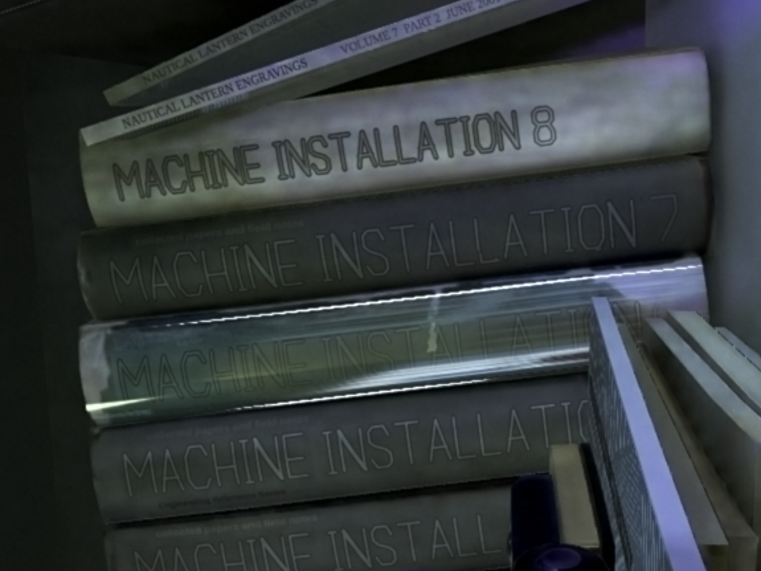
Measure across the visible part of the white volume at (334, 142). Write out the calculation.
True size ≈ 25.2 cm
Edge pixels: (82, 176), (710, 93)
Size in the image = √((710 − 82)² + (176 − 93)²) = 633 px
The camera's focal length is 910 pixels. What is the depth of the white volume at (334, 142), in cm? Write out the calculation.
Distance = focal length × true size / size in the image = 910 × 25.2 / 633 = 36.2 cm
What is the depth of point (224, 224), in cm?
36.3
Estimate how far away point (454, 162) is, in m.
0.364
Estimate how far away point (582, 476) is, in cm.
14.3
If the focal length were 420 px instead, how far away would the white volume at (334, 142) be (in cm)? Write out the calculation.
Distance = focal length × true size / size in the image = 420 × 25.2 / 633 = 16.7 cm
